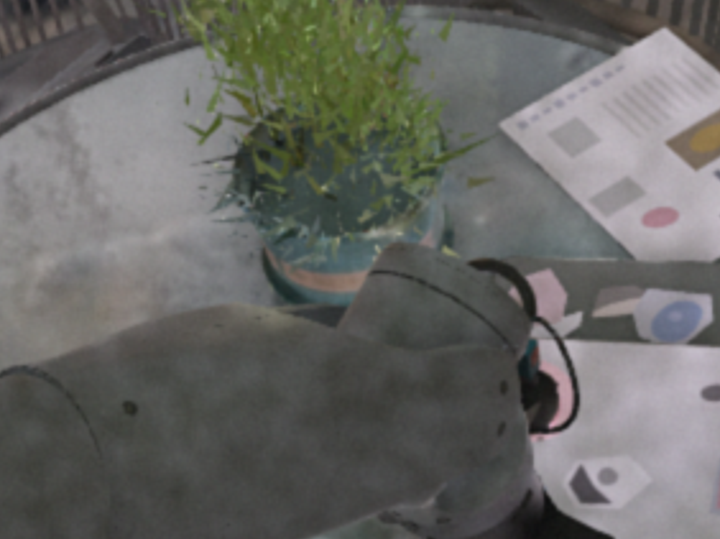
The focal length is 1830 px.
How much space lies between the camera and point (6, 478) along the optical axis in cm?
60.2

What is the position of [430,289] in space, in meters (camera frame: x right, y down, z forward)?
(0.030, 0.009, 0.770)

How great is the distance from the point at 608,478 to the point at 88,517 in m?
0.517

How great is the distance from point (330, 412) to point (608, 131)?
2.273ft

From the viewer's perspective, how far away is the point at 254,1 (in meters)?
1.135

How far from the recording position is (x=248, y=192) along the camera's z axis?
48.66 inches

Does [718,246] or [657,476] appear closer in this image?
[657,476]

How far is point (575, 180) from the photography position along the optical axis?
4.305 ft

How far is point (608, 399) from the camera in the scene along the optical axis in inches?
44.03

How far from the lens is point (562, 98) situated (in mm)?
1367

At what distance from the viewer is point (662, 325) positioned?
3.869 ft

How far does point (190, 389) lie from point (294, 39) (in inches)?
23.00

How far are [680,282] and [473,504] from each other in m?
0.422

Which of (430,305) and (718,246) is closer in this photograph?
(430,305)

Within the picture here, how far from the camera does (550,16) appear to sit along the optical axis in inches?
72.42

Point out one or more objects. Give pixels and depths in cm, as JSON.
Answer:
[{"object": "potted plant", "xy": [384, 187], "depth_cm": 122.2}, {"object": "white printed paper", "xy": [667, 185], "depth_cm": 129.4}]

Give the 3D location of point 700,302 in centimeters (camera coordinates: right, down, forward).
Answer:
(22.1, 2.2, 118.6)
